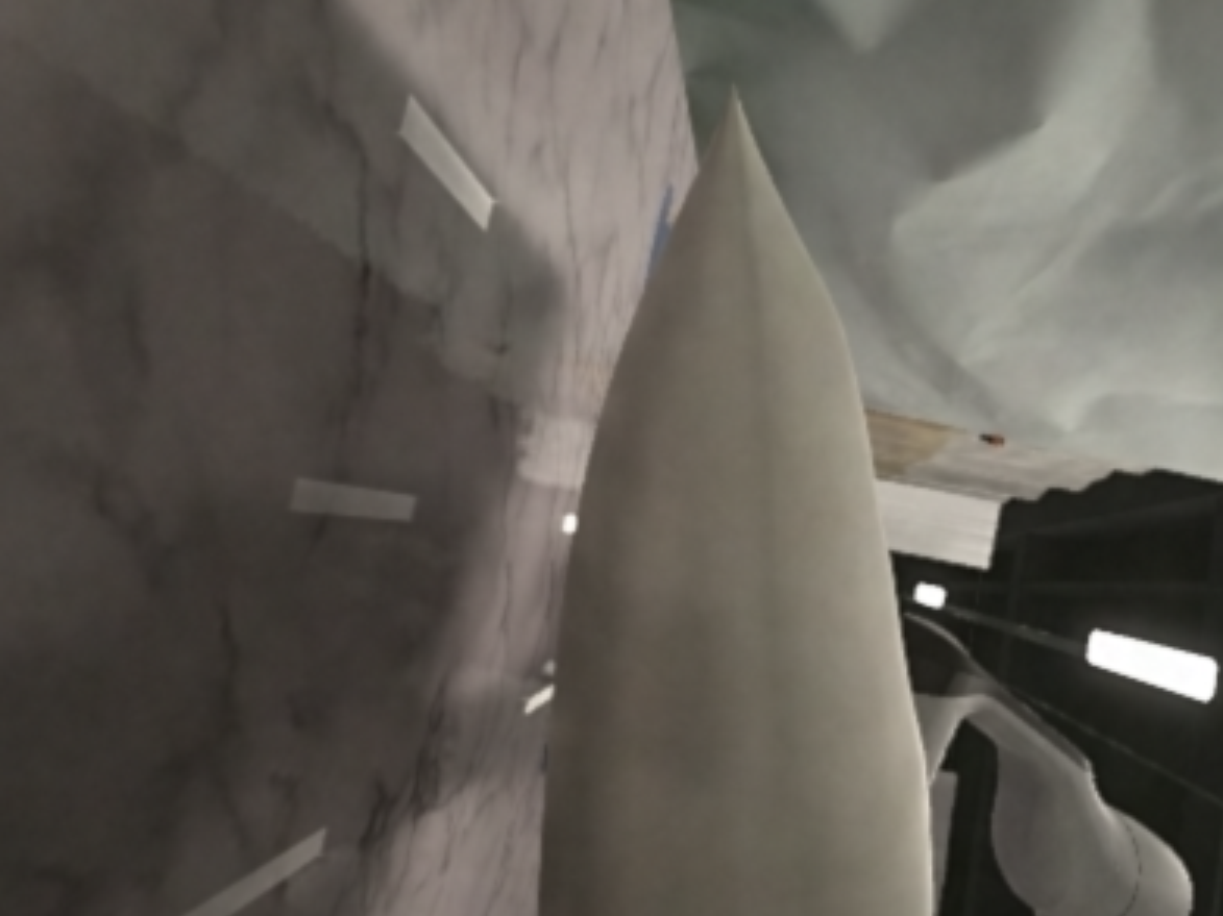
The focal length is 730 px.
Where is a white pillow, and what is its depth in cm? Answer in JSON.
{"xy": [736, 851], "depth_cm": 12.4}
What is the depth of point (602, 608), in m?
0.149
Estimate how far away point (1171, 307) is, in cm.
99.6
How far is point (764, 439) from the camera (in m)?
0.137
